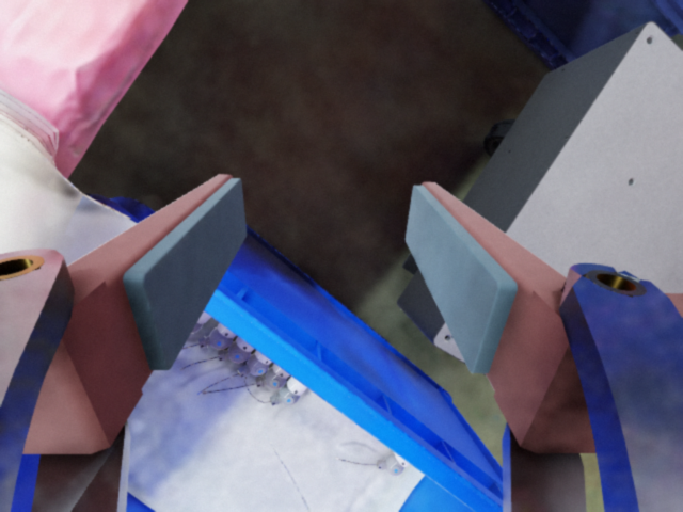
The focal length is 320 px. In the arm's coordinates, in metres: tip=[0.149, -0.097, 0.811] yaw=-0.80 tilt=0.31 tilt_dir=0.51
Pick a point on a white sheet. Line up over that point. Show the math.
White sheet: pixel (34, 132)
Going straight down, the gripper lands at: (304, 199)
Offset right in the picture ≈ -0.126 m
Offset up in the picture ≈ 0.028 m
Picture right, in the arm's axes = (cos(yaw), sin(yaw)) = (cos(-0.80), sin(-0.80)) = (0.697, -0.717)
Picture up, in the arm's axes = (-sin(yaw), cos(yaw)) = (0.717, 0.697)
Move = offset right × picture right + offset up × picture up = -0.126 × (0.697, -0.717) + 0.028 × (0.717, 0.697) = (-0.068, 0.110) m
New position = tip + move = (0.149, -0.097) + (-0.068, 0.110) = (0.081, 0.013) m
Length of the move = √((-0.068)² + 0.110²) = 0.129 m
Lined up already (within 0.02 m)? 0.129 ≥ 0.02, so no
